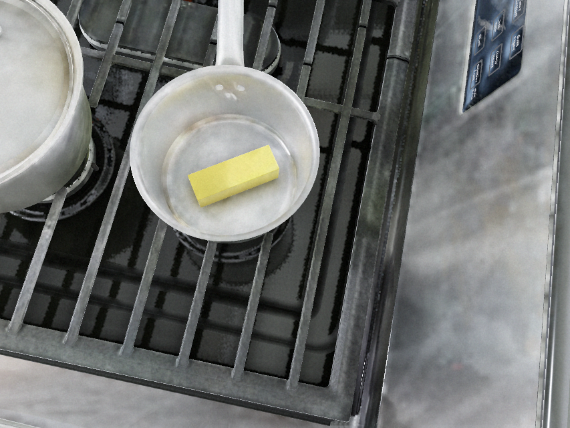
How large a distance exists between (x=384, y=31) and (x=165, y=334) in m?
0.427

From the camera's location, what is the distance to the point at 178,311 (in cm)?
49.7

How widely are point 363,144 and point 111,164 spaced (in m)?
0.283

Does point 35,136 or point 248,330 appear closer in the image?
point 35,136

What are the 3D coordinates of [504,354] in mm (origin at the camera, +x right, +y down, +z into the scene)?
(110, 70, 246)

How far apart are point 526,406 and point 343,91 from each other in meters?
0.439

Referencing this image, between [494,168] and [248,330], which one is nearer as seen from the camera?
[494,168]

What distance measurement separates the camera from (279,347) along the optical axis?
1.592 ft

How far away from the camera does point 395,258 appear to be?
1.590 ft

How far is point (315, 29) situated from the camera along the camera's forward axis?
53.8 centimetres

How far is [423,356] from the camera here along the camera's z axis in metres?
0.322

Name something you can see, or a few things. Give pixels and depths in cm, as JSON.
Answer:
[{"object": "small open steel pot", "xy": [222, 120], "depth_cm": 49.4}, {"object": "stovetop", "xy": [310, 398], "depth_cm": 44.2}]

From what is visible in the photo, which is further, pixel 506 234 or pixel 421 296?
pixel 421 296

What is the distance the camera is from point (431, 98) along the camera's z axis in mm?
416

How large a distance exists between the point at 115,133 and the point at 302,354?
0.321 meters

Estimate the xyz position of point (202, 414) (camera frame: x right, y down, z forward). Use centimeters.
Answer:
(-13.7, 33.1, 81.6)

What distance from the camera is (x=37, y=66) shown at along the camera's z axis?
0.398 m

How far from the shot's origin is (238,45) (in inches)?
17.09
